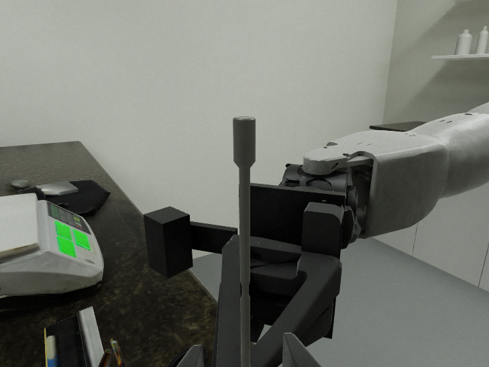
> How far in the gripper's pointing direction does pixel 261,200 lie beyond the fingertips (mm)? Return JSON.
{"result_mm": 111}
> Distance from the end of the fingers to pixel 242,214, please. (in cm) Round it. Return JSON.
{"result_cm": 5}
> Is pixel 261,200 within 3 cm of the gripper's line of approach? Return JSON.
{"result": true}
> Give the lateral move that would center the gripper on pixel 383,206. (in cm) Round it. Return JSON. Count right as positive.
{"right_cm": 14}
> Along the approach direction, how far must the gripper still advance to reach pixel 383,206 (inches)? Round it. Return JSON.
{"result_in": 9}
